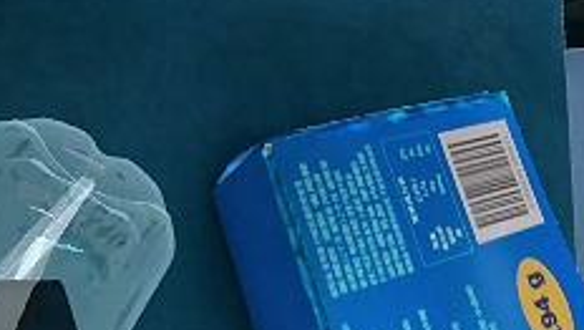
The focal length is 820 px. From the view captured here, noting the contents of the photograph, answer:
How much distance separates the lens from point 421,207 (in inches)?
9.69

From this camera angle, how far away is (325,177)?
0.236 m

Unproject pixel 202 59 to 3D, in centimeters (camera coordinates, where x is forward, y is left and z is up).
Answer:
(28.6, 3.1, 3.7)

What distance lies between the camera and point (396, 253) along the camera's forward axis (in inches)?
9.35

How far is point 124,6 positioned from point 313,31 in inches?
2.80

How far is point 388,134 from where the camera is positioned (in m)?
0.250

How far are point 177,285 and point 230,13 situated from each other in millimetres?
101

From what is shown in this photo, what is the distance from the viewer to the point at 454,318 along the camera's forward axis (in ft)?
0.782

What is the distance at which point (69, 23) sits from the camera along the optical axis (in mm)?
271

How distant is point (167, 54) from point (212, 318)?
91 mm

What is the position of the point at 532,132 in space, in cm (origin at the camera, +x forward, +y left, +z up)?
(34.0, -10.2, 1.4)

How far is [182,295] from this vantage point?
257 mm

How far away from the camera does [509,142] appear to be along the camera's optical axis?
269 mm

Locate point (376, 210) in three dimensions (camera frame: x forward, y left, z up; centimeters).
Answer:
(23.9, -2.5, -1.3)

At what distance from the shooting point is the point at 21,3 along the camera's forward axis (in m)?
0.266
